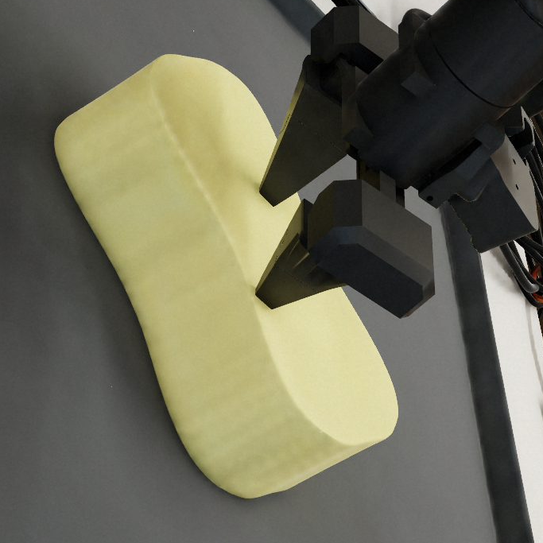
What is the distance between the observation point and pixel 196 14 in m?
1.28

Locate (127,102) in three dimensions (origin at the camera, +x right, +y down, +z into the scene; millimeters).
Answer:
(-72, -84, 1004)

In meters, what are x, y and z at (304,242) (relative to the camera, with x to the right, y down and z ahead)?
(0.015, -0.013, 0.921)

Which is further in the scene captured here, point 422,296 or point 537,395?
point 537,395

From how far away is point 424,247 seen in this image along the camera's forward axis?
3.019 ft

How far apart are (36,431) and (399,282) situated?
17.6cm

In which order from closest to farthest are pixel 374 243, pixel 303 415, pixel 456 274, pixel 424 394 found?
pixel 374 243
pixel 303 415
pixel 424 394
pixel 456 274

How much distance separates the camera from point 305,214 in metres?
0.93

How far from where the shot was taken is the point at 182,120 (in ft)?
3.31

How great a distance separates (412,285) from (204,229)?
0.13 m

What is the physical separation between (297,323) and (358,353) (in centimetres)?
5.6

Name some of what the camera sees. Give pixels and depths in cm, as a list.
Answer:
- yellow sponge (291, 368): 97.6 cm

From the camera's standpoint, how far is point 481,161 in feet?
3.11

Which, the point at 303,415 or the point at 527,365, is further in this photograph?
the point at 527,365

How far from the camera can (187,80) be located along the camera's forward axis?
1.04 metres

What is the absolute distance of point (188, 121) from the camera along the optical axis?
3.333 ft

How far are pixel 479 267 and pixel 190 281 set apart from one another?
0.50m

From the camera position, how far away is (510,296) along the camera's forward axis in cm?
156.2
